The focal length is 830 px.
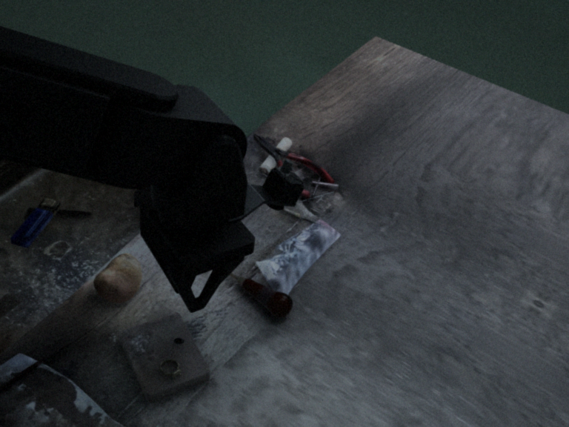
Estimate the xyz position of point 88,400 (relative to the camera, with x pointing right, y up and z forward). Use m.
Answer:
(-0.170, -0.162, 0.723)

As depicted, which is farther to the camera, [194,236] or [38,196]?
[38,196]

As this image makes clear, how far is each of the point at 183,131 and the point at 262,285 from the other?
267 millimetres

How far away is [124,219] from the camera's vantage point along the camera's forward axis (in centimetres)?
104.6

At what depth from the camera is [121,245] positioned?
1012 mm

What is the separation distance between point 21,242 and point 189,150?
1.504 feet

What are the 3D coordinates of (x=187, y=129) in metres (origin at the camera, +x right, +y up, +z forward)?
(-0.070, 0.060, 0.600)

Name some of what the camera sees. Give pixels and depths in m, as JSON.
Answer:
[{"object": "red handled pliers", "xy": [305, 161], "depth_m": 0.980}, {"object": "square block", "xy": [158, 345], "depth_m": 0.763}]

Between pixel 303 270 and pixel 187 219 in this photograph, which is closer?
pixel 187 219

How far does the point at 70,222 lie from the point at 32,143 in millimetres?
483

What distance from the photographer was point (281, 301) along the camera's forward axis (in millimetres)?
804

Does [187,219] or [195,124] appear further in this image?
[187,219]

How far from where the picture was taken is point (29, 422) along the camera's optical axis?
702 mm

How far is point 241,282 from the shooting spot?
32.94 inches

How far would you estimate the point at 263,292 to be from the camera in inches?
32.19

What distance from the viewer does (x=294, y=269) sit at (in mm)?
865

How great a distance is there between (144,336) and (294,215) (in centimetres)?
23.8

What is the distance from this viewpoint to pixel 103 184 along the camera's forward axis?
1.092m
